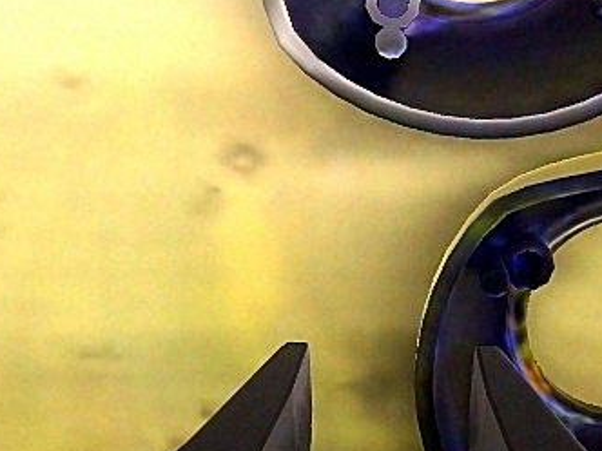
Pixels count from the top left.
How far are the point at (289, 19) and the point at (285, 299) from each other (centimetres)?
5.3 cm.
depth of the point at (285, 299)
(Unit: centimetres)
14.7 cm.
Say whether the point at (17, 218) is located less than 10 cm from the camera that shot this.
No.
The point at (272, 78) and the point at (26, 124): distance (centimetres)?
3.8 cm.
